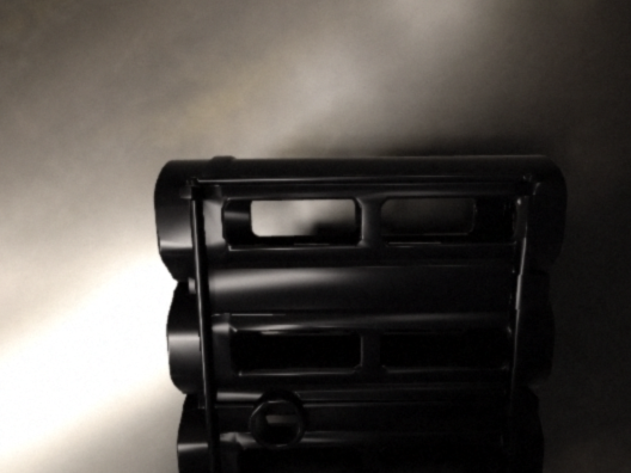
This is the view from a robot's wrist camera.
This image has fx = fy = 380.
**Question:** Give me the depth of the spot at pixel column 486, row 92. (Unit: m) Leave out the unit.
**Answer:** 0.093

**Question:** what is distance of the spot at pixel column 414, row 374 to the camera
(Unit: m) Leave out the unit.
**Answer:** 0.062

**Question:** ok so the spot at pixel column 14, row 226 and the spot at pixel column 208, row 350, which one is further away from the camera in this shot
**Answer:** spot at pixel column 14, row 226

